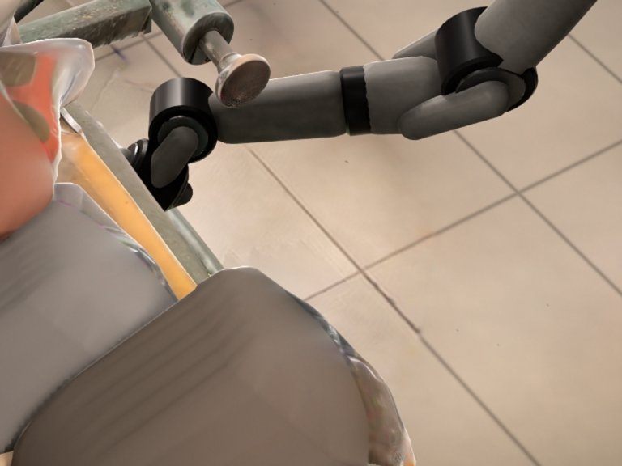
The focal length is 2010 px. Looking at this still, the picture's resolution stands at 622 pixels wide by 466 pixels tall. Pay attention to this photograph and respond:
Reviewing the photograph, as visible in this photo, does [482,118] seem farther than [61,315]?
Yes

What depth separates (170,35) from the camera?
158.2 cm

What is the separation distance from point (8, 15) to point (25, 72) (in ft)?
0.13

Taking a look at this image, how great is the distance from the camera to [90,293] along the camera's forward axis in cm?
122.7

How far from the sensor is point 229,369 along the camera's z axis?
3.830ft

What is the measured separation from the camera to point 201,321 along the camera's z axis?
1.20 metres

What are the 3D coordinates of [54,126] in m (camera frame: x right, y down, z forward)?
(-0.170, -0.070, 1.327)

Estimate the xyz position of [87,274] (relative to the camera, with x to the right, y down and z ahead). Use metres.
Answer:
(-0.138, 0.026, 1.235)

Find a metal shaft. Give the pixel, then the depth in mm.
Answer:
(250, 70), 1541 mm

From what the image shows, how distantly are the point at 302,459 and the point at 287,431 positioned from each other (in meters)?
0.02

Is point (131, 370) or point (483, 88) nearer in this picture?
point (131, 370)

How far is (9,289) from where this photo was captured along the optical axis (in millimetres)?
1235

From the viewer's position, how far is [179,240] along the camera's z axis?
1400mm

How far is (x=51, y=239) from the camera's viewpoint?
1.26m

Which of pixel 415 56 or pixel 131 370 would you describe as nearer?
pixel 131 370

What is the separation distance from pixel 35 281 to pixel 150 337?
0.09 metres

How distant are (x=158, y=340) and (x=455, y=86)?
26.36 inches

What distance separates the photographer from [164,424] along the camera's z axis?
1156mm
